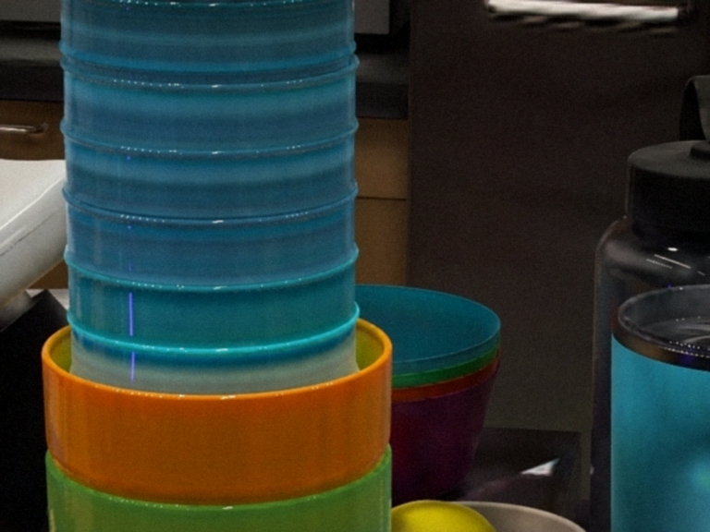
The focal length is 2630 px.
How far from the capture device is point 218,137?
614mm

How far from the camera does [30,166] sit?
2.434 feet

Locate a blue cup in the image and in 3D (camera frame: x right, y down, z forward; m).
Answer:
(259, 124), at (-0.022, -0.033, 0.616)

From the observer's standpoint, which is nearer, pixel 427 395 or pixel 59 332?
pixel 59 332

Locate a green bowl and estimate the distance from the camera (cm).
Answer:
(421, 377), 103.6 cm

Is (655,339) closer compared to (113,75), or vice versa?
(113,75)

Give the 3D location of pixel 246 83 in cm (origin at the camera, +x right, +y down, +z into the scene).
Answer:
(-2.5, -4.3, 61.4)

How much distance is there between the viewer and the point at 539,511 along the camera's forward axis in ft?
2.861

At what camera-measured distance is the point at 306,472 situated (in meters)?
0.631

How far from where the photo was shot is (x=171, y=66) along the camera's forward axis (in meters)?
0.611

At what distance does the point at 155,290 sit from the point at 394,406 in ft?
1.373

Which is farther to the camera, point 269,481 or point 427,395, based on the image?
point 427,395

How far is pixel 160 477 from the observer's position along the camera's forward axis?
0.626 m

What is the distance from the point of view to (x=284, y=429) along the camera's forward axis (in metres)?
0.625

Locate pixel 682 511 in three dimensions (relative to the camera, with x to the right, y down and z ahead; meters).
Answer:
(0.107, 0.080, 0.862)

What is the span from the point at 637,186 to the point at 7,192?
342 mm

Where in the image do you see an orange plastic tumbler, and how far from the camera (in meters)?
(265, 459), 0.625 meters

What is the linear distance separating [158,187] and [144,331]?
0.117ft

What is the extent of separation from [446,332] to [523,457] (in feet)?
0.207

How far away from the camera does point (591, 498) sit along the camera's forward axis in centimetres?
104.3
